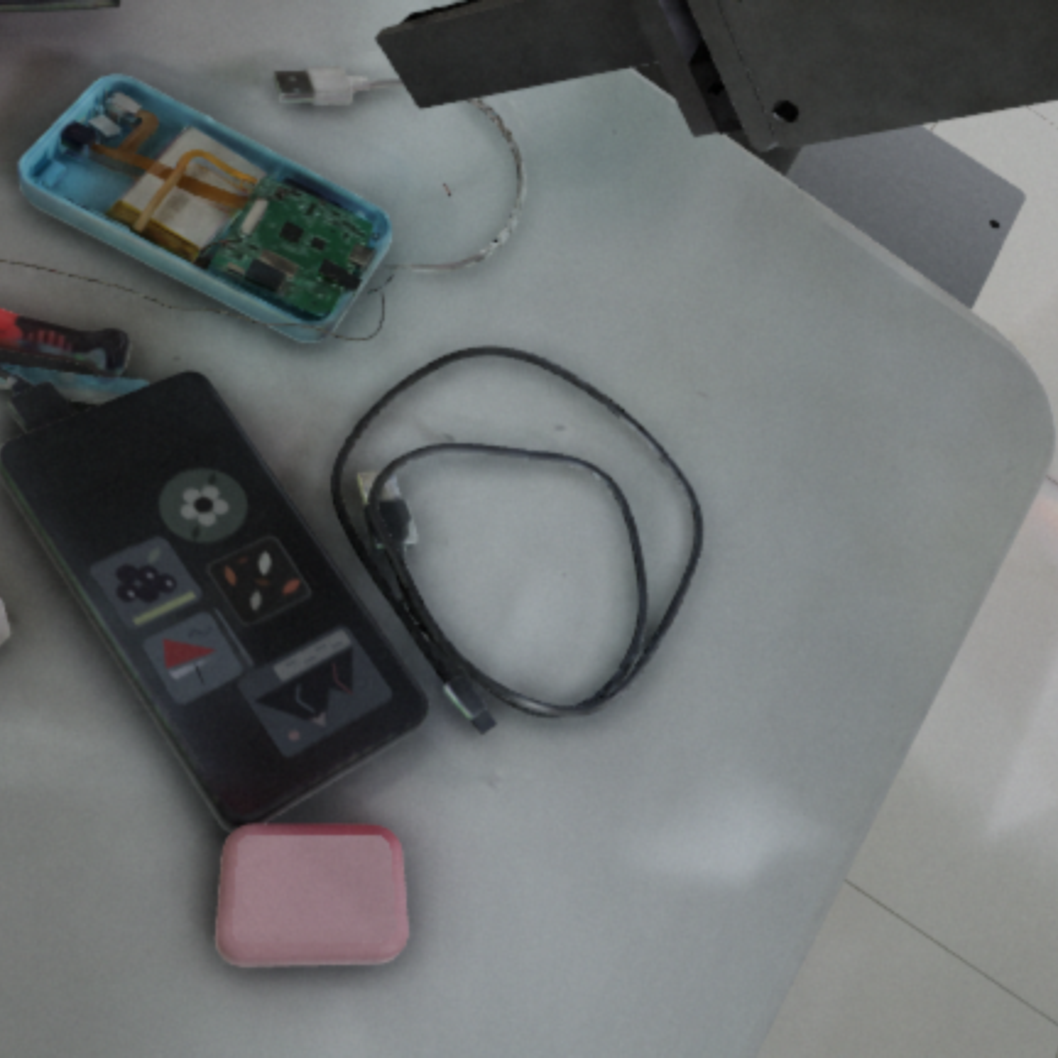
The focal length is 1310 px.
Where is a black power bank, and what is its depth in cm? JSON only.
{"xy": [243, 691], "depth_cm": 39.0}
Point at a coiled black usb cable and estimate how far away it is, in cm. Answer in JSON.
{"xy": [395, 513], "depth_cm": 44.1}
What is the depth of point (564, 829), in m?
0.418
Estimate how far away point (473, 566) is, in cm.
45.0
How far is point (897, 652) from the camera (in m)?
0.491
